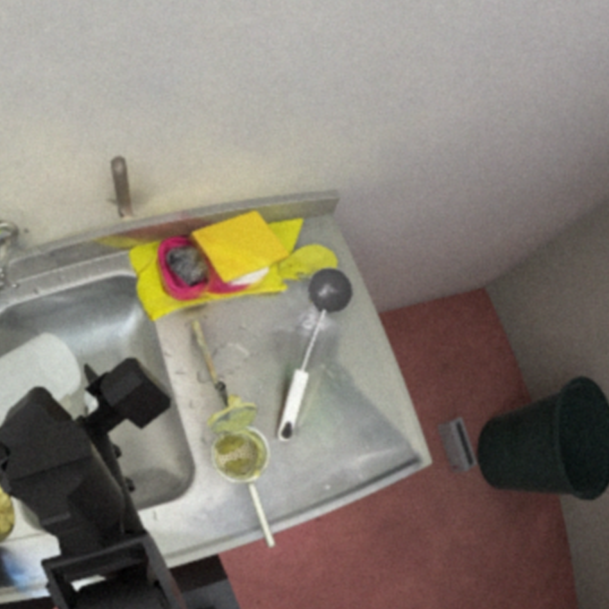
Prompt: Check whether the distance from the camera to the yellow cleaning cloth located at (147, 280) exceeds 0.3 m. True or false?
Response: true

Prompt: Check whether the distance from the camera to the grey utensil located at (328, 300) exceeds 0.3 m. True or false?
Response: true

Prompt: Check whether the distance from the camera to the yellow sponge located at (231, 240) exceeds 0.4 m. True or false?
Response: true

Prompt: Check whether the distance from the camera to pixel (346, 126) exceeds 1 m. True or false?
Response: false

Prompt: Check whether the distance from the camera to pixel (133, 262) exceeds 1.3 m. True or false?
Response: false

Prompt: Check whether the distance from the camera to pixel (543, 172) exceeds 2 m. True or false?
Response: false

